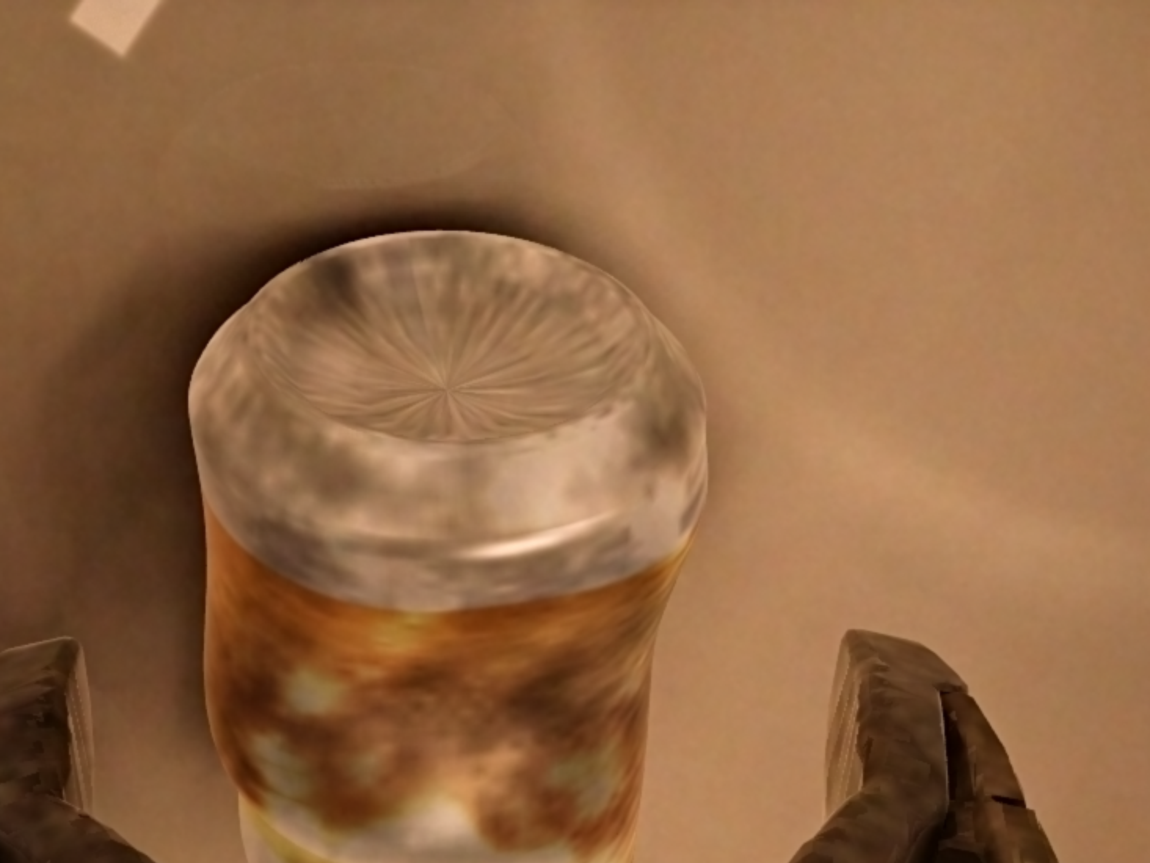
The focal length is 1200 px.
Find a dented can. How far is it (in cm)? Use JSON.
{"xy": [479, 604], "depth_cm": 12.4}
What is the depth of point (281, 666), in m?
0.14
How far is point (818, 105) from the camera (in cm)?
16.4
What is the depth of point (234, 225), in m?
0.16
